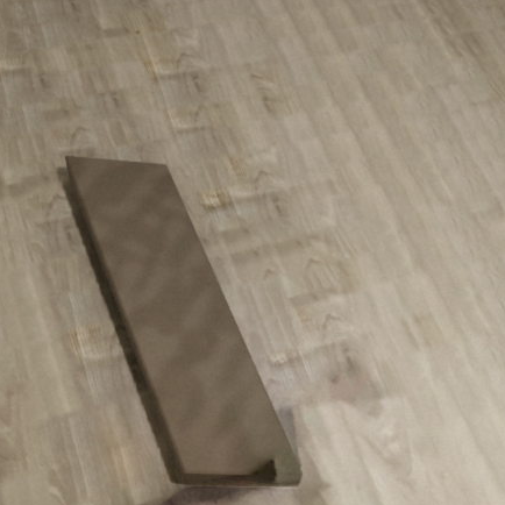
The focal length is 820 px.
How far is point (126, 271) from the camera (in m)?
1.199
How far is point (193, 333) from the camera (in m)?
1.168
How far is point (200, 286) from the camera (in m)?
1.209
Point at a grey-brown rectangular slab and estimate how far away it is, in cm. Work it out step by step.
Position in the image: (218, 422)
Edges: (131, 343), (226, 302)
Apparent size = √((226 − 131)² + (343 − 302)²) = 103 px
Actual size ≈ 14.7 cm
Distance = focal length × actual size ÷ apparent size = 820 × 14.7 ÷ 103 = 117.0 cm
